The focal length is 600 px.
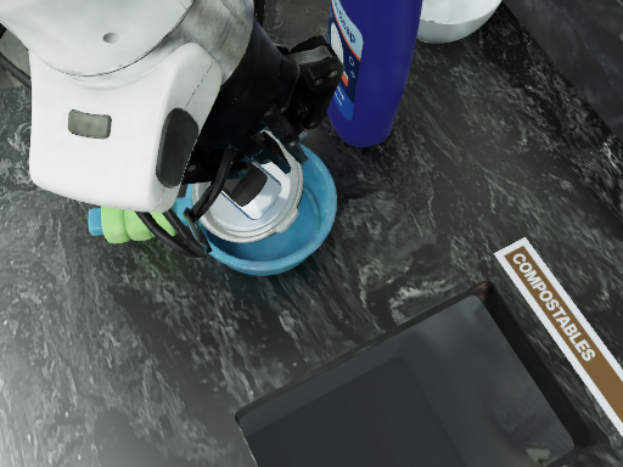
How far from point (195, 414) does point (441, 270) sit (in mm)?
228

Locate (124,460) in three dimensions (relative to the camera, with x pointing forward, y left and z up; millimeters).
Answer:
(433, 135, -164)

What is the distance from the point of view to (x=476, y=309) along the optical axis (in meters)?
0.836

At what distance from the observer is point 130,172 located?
0.239 metres

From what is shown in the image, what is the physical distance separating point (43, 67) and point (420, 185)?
0.354 metres

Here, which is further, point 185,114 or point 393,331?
point 393,331

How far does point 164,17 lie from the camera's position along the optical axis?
214 mm

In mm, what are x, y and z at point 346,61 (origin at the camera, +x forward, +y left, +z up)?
(462, -27, 133)

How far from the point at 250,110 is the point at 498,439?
824 mm

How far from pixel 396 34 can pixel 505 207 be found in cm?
20.0

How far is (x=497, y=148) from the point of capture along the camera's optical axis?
0.551m

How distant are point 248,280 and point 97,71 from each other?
0.284m

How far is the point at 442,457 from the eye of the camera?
114.0 cm

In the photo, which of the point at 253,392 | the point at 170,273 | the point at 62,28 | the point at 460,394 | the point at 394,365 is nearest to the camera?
the point at 62,28

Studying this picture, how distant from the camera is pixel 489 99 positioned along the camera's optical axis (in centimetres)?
57.4

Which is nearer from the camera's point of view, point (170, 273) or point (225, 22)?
point (225, 22)

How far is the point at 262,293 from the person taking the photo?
1.599 ft

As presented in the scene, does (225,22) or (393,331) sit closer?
(225,22)

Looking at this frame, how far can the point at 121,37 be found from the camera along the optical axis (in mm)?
212

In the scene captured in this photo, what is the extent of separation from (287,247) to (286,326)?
66 millimetres

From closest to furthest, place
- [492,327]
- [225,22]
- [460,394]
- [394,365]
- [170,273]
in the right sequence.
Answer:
[225,22], [170,273], [492,327], [460,394], [394,365]

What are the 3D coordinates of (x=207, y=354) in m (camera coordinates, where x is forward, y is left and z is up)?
(0.466, 0.081, -0.094)

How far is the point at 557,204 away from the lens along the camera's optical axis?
52.9 cm
